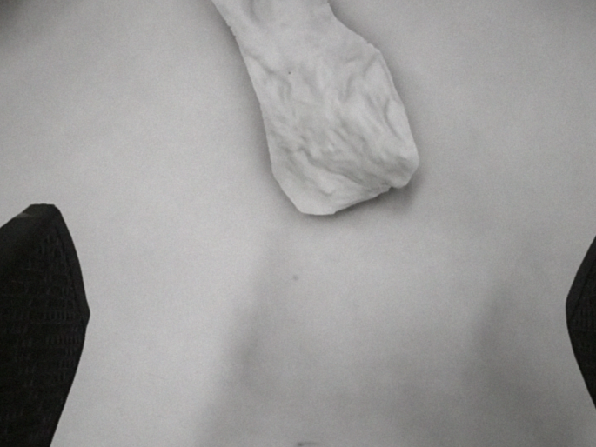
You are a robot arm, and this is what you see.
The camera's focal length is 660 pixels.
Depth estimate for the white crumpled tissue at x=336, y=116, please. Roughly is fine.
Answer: Roughly 19cm.
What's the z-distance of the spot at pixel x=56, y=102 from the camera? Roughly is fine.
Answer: Roughly 21cm.
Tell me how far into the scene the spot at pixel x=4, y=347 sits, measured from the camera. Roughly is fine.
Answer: Roughly 8cm.
